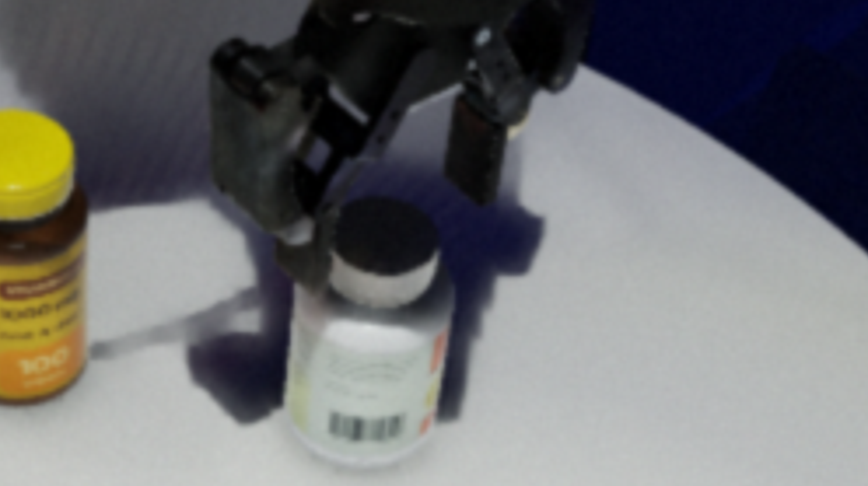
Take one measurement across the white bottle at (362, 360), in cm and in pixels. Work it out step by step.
Real size: about 5.3 cm
Endpoints: (290, 354), (440, 368)
Size in pixels = sqrt((440 - 290)^2 + (368 - 354)^2) = 151 px
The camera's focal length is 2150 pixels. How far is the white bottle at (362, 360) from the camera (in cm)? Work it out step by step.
Distance from the camera = focal length * real size / size in pixels = 2150 * 5.3 / 151 = 75.5 cm
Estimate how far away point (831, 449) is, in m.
0.843
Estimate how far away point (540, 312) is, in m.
0.864
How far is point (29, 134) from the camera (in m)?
0.724
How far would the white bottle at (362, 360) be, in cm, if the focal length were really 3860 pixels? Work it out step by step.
Distance from the camera = focal length * real size / size in pixels = 3860 * 5.3 / 151 = 135.5 cm
